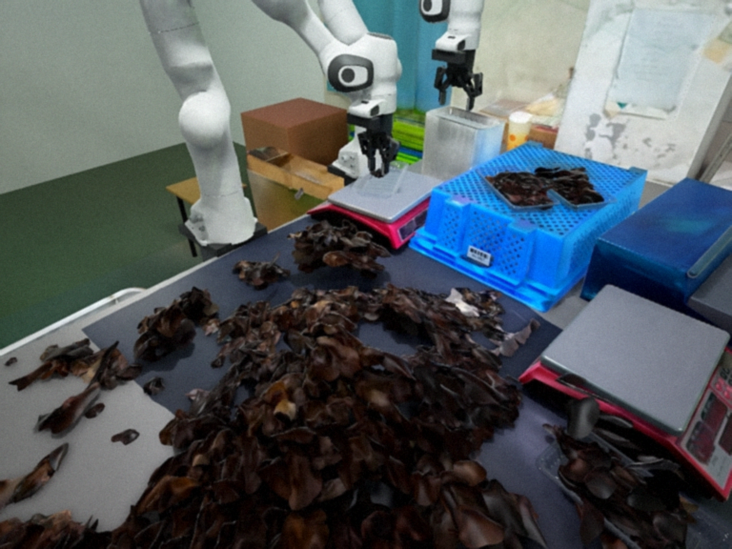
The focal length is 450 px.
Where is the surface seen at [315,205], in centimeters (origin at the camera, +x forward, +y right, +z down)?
(222.7, -25.4, -34.4)

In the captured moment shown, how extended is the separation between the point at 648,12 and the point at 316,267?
1.328 meters

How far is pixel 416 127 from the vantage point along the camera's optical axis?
2695 mm

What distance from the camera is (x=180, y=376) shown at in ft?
2.880

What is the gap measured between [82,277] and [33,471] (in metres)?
2.006

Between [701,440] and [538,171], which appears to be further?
[538,171]

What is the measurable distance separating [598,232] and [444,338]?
53.8cm

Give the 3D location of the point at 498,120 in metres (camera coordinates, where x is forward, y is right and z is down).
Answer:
(1.428, 0.425, -0.491)

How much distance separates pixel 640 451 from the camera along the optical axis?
2.347 feet

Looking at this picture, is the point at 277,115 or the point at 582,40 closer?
the point at 582,40

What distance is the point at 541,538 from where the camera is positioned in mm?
611

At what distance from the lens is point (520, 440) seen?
76.1 centimetres

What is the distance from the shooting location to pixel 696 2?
4.357ft

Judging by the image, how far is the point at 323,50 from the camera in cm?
113.4

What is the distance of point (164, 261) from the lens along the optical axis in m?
2.548

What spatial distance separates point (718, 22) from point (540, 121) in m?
0.664

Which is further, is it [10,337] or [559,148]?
[10,337]
